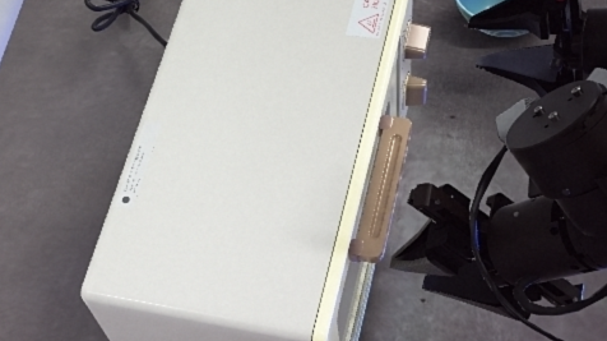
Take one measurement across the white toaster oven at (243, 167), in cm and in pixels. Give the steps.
Physical size ≈ 23.1 cm
Endpoints: (133, 137), (394, 209)
Size in pixels = sqrt((394 - 133)^2 + (209 - 137)^2) = 271 px
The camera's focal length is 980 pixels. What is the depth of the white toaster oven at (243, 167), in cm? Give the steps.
Distance from the camera = focal length * physical size / size in pixels = 980 * 23.1 / 271 = 83.5 cm
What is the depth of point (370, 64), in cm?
84.5
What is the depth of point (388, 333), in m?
0.950
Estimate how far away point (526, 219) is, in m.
0.646
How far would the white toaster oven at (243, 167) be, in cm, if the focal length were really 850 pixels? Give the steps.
Distance from the camera = focal length * physical size / size in pixels = 850 * 23.1 / 271 = 72.5 cm
